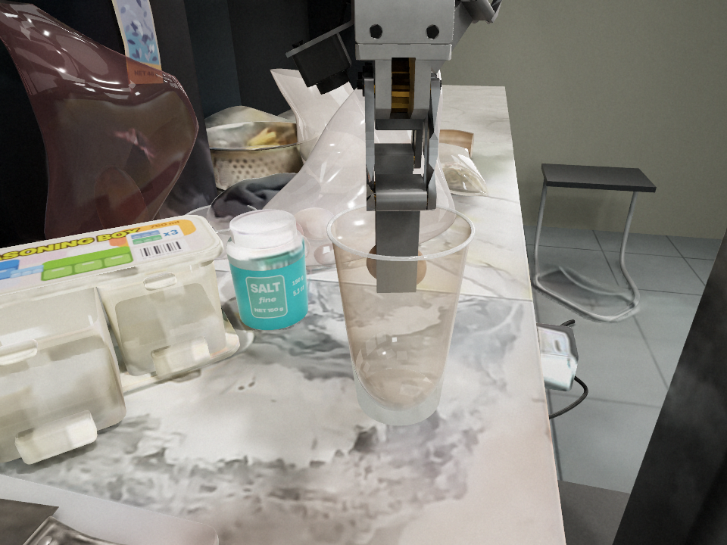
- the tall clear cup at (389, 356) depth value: 28.3 cm
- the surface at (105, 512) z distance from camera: 26.3 cm
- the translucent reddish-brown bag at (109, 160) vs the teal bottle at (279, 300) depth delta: 7.5 cm
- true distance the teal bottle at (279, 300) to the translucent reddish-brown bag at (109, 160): 23.1 cm
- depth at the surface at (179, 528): 25.2 cm
